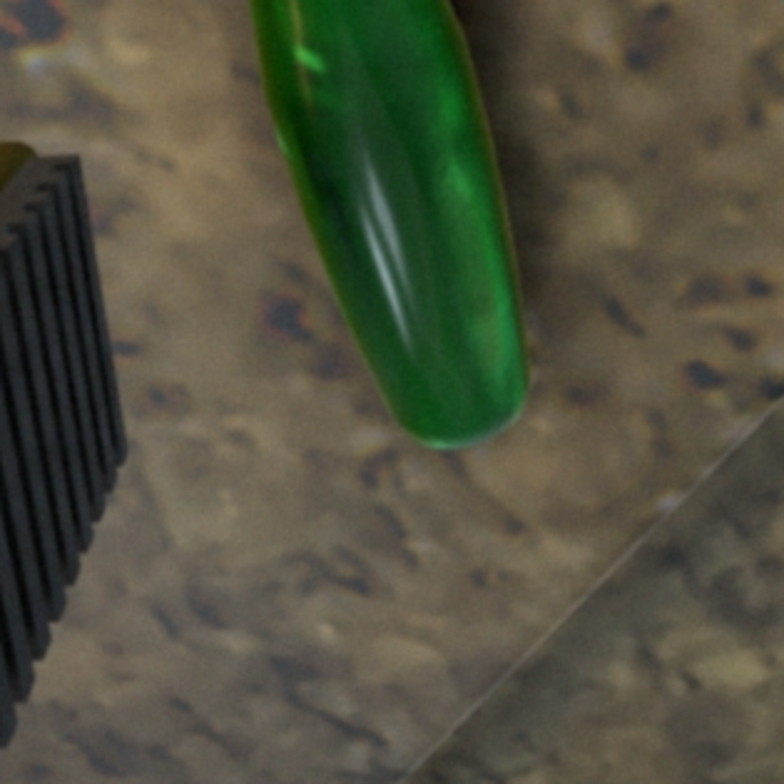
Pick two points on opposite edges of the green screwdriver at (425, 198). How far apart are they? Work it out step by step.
True span: about 2.2 cm
Edge pixels: (308, 229), (500, 179)
Span in pixels = sqrt((500 - 308)^2 + (229 - 179)^2) = 198 px
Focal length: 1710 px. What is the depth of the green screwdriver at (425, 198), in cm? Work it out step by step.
Distance = focal length * true span / span in pixels = 1710 * 2.2 / 198 = 19.0 cm
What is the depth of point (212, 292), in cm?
22.0
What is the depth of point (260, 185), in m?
0.21
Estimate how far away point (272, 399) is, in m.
0.23
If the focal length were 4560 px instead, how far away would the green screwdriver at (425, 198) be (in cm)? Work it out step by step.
Distance = focal length * true span / span in pixels = 4560 * 2.2 / 198 = 50.7 cm
